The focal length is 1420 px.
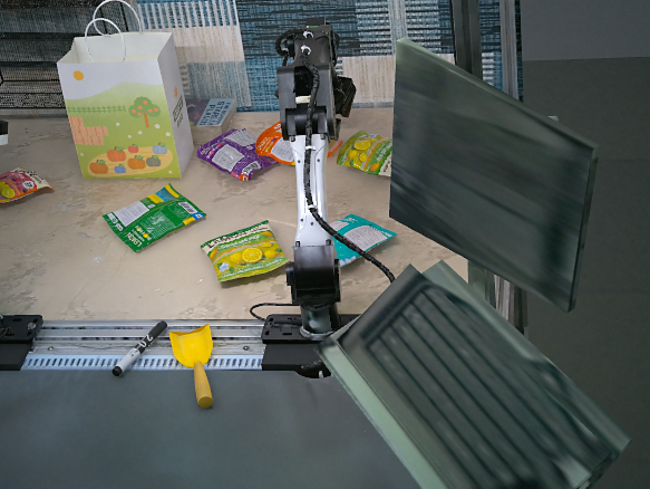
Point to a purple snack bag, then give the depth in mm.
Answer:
[231, 149], 2884 mm

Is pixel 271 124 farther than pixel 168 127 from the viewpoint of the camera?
Yes

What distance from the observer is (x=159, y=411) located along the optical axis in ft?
7.616

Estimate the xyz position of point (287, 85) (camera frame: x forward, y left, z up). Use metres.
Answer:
(2.404, 0.064, 0.269)

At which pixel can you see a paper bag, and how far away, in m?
(114,83), 2.776 m

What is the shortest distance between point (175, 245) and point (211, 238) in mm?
69

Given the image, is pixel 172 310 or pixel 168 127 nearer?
pixel 172 310

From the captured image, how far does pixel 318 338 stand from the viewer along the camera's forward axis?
2.381 metres

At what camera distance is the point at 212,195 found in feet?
9.247

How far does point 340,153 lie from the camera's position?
111.31 inches

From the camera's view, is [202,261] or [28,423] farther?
[202,261]

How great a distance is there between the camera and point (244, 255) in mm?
2589

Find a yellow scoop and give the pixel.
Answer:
[191,353]

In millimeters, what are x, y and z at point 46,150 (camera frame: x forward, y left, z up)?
(3037, 596, 201)

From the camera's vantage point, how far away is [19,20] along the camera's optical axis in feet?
9.913

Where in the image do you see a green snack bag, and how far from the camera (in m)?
(166, 217), 2.734 m

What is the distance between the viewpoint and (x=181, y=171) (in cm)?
288.0

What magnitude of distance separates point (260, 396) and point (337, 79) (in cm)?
69.1

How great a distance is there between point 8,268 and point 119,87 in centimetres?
41.3

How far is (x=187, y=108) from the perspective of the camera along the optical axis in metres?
3.054

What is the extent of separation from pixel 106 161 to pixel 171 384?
67.7 cm
